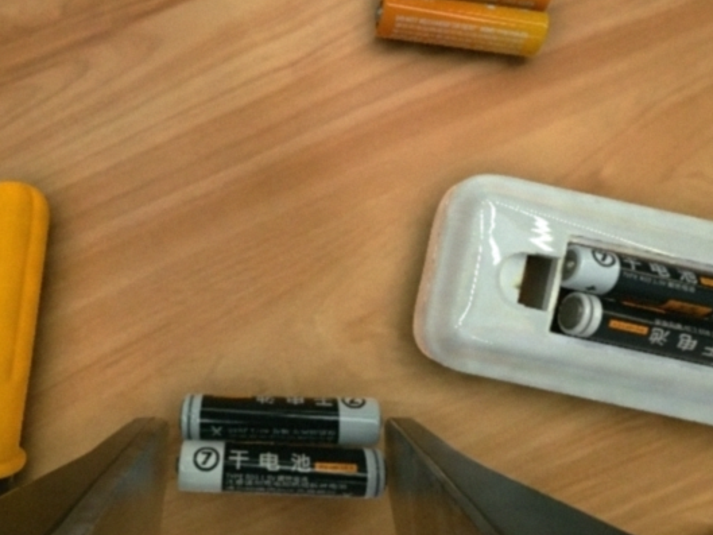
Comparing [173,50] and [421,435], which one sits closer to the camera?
[421,435]

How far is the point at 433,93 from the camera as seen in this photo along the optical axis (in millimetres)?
142

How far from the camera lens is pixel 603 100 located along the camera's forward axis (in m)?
0.150

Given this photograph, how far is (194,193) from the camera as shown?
5.12 inches

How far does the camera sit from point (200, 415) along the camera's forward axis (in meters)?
0.098

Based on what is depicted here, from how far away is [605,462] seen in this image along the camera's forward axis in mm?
148

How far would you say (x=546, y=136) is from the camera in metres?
0.147

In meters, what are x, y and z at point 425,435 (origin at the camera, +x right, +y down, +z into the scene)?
(0.012, 0.032, 0.096)

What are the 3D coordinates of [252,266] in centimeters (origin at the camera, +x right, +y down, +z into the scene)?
(-3.0, 0.0, 13.2)

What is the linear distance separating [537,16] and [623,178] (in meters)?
0.050

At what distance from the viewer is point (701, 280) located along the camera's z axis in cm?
12.3

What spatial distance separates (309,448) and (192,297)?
0.053m

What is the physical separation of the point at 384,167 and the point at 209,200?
49 millimetres

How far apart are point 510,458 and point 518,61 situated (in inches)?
4.32

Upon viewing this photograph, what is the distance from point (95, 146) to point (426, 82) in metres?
0.093

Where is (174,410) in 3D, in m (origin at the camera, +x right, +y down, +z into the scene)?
(-0.051, 0.039, 0.128)

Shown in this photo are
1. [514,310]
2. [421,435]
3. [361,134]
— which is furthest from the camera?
[361,134]

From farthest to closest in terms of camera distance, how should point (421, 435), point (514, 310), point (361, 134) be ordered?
point (361, 134) → point (514, 310) → point (421, 435)

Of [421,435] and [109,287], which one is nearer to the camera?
[421,435]

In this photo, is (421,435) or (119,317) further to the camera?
(119,317)

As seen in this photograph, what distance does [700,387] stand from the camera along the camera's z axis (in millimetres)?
129

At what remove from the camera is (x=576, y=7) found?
150 millimetres

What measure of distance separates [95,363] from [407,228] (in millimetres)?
94
